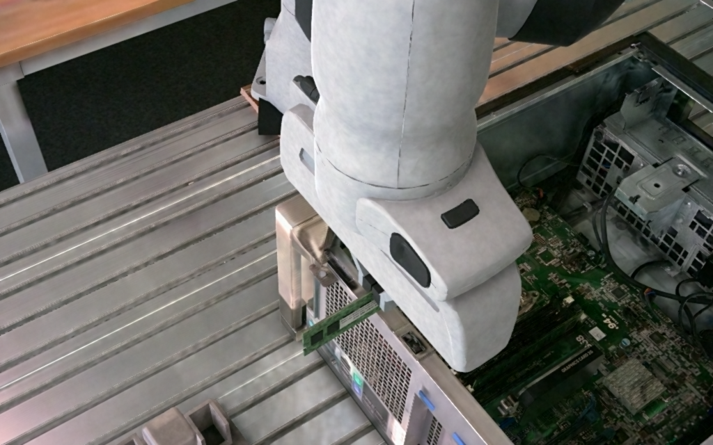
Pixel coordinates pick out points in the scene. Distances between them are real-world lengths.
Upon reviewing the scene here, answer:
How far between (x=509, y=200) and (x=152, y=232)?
0.534 metres

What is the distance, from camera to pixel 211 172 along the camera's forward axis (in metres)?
0.949

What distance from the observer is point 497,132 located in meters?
0.809

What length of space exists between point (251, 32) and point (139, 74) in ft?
1.165

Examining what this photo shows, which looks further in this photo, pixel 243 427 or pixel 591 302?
pixel 591 302

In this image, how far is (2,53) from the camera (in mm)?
1116

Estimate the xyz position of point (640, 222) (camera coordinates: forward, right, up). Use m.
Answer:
(0.889, 0.309, 0.000)

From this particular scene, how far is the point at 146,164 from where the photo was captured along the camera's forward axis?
939 mm

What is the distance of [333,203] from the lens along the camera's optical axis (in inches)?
17.60

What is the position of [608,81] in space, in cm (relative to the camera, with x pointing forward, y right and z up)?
(87.5, 27.1, 15.1)

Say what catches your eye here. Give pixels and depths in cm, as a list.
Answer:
- graphics card (523, 409): 68.7 cm
- green memory module (336, 323): 56.0 cm

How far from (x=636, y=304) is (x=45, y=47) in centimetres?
85.7

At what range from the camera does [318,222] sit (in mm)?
673

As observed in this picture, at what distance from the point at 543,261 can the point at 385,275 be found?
1.277ft

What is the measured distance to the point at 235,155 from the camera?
956 millimetres

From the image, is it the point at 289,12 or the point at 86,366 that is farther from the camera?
the point at 289,12

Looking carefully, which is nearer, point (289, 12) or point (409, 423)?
point (409, 423)

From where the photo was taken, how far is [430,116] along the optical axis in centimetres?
37.5
